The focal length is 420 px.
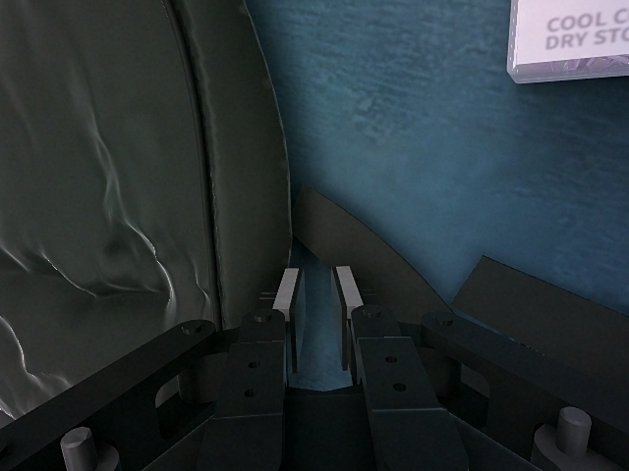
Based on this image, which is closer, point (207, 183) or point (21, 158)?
point (207, 183)

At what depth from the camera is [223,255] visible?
0.492ft

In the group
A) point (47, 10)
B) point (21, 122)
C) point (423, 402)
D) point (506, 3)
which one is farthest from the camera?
point (21, 122)

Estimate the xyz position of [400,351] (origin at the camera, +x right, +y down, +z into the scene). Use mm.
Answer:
(18, 25, 89)

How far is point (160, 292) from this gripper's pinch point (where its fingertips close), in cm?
8.2

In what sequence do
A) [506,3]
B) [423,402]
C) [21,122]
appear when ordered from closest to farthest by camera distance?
[423,402]
[506,3]
[21,122]

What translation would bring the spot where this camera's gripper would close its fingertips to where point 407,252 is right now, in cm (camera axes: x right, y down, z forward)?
(3.5, -1.7, 0.7)

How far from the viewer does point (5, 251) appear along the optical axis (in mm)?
216

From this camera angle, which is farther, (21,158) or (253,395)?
(21,158)

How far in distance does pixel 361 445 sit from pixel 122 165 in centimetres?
13.9

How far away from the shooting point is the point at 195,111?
0.142 meters

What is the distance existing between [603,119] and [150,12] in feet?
0.488

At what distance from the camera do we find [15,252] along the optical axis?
0.686 feet

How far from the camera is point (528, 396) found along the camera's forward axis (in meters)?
0.086

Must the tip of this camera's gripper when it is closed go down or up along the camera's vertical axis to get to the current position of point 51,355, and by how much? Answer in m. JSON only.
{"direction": "down", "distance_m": 0.034}

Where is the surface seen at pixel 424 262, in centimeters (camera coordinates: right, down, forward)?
(4.2, 1.0, 16.0)

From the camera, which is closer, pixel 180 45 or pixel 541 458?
pixel 541 458

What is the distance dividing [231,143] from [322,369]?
11.4cm

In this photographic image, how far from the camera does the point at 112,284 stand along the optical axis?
0.194 meters

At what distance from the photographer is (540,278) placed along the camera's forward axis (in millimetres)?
143

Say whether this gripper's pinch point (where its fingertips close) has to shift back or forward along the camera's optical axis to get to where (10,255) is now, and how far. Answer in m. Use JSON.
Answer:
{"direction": "forward", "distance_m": 0.063}

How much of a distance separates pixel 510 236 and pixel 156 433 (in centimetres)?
12.3

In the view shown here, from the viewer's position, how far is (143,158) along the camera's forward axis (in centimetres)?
15.9

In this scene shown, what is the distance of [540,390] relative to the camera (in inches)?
3.30

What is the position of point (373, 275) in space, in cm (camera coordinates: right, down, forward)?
(2.4, 1.6, 16.5)

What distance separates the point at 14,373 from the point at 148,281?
10.2cm

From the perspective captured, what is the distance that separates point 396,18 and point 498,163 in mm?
60
